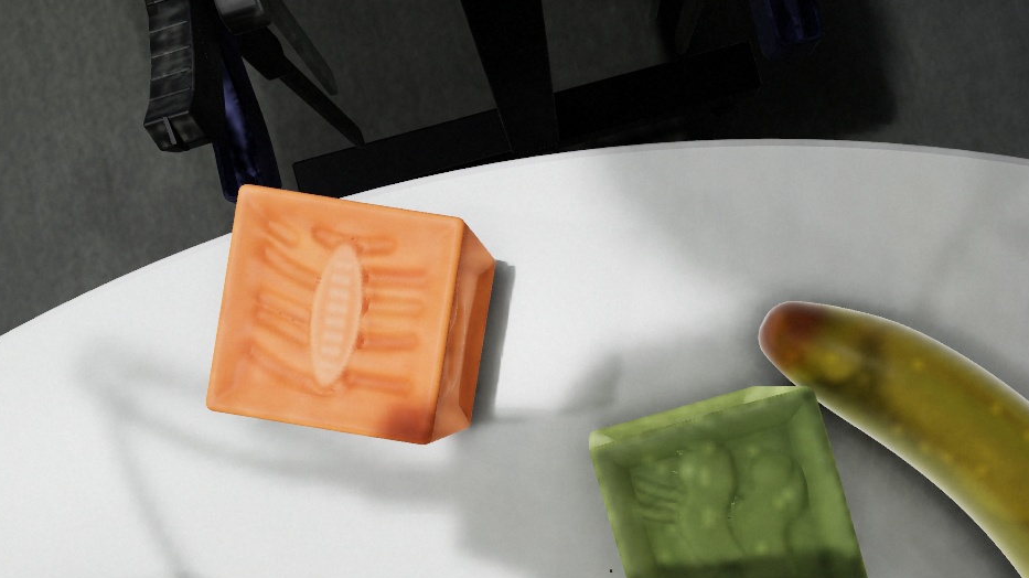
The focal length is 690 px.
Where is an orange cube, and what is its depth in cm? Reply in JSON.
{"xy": [372, 356], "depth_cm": 16.2}
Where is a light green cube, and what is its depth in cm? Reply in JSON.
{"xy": [710, 532], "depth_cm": 15.8}
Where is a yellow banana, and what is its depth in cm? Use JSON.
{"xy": [931, 389], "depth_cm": 17.8}
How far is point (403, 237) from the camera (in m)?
0.161
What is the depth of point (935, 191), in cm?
21.3
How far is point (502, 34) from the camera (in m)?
0.560
